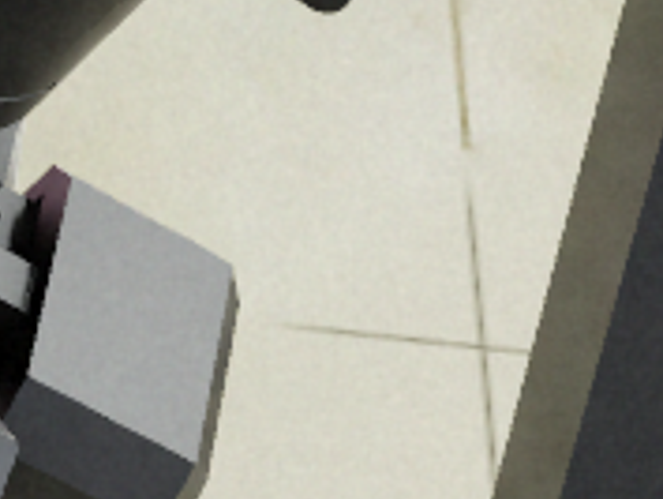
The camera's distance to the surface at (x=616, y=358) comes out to 47 inches.
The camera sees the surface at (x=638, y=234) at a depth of 45 inches.
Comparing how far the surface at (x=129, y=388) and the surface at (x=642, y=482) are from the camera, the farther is the surface at (x=642, y=482).
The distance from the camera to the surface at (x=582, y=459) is 48 inches.
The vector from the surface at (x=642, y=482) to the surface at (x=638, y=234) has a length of 4 inches.
